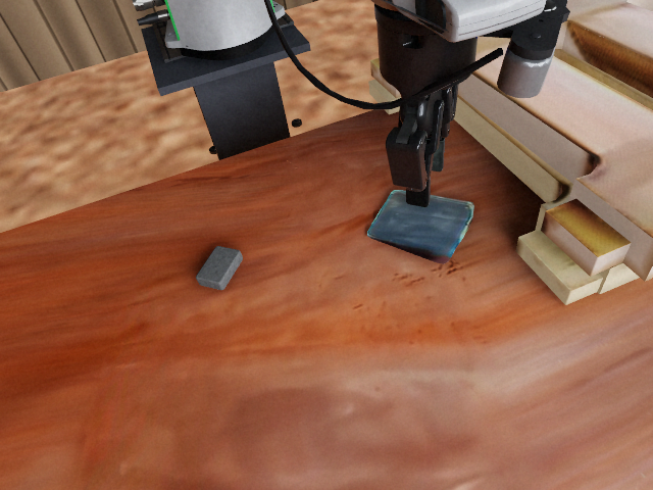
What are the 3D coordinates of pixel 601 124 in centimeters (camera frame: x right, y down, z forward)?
(24.2, -10.6, 43.6)

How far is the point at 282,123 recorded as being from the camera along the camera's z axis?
0.871 meters

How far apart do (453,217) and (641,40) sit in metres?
0.291

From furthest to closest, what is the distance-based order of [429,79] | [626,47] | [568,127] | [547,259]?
[626,47] > [568,127] > [547,259] > [429,79]

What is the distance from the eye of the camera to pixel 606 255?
1.178ft

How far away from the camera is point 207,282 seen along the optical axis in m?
0.452

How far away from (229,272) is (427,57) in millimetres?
249

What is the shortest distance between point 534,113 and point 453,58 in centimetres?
14.5

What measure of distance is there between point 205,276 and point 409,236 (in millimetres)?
192

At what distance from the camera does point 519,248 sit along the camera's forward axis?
0.431 metres

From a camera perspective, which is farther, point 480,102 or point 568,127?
point 480,102

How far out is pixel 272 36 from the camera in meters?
0.770

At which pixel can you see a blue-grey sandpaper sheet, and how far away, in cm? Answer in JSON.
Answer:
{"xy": [434, 237], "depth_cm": 45.8}

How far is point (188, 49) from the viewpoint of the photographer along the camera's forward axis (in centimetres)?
73.8

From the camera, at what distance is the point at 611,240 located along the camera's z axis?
14.35 inches

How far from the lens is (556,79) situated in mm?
496

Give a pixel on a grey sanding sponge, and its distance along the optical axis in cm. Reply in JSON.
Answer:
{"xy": [224, 262], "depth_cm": 46.2}

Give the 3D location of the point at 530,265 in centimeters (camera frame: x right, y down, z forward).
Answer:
(17.5, 1.8, 42.5)

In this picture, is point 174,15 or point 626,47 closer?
point 626,47
